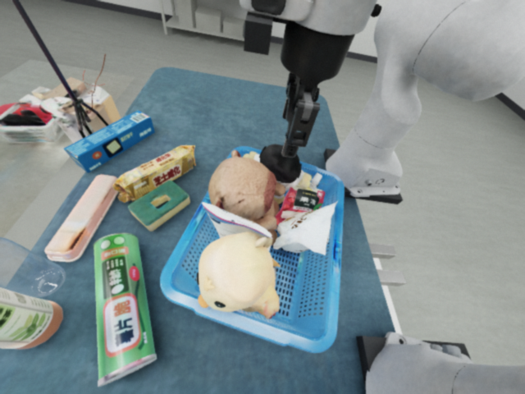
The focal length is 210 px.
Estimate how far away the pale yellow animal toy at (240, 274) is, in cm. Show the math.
Real size ≈ 9.4 cm
Edges: (234, 310), (248, 231)
Size in pixels = √((248 - 234)² + (310 - 231)²) = 80 px
Depth = focal length × real size / size in pixels = 210 × 9.4 / 80 = 24.7 cm
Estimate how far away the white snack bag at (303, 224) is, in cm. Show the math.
Real size ≈ 9.1 cm
Edges: (283, 220), (329, 230)
Size in pixels = √((329 - 283)² + (230 - 220)²) = 47 px
Depth = focal length × real size / size in pixels = 210 × 9.1 / 47 = 40.7 cm
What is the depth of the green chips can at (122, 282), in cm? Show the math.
Real size ≈ 19.4 cm
Edges: (121, 233), (126, 365)
Size in pixels = √((126 - 121)² + (365 - 233)²) = 132 px
Depth = focal length × real size / size in pixels = 210 × 19.4 / 132 = 30.9 cm
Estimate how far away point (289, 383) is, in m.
0.335
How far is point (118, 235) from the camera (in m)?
0.364
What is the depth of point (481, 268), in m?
1.410
